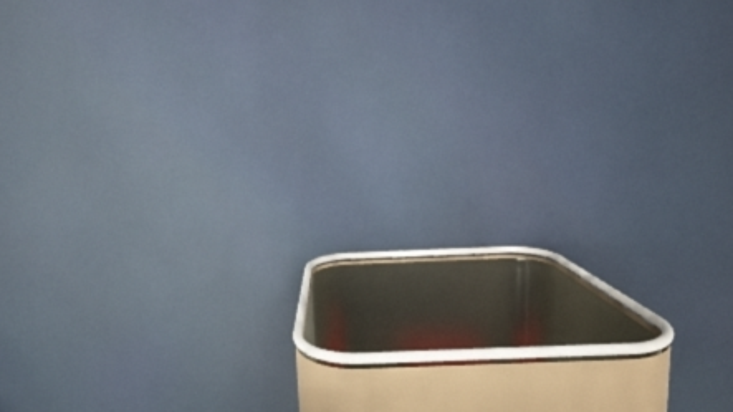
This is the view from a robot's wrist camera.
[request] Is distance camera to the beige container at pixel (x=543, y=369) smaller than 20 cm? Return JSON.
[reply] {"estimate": true}
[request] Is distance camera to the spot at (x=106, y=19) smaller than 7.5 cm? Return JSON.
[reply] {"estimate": false}
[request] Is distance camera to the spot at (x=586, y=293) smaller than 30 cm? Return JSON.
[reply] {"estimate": true}
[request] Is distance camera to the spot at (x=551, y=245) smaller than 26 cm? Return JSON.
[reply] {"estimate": true}
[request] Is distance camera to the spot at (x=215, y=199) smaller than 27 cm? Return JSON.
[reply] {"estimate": true}
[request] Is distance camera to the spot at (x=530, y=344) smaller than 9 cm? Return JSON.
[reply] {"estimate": false}
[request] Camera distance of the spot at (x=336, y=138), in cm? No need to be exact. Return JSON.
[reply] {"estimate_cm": 16}
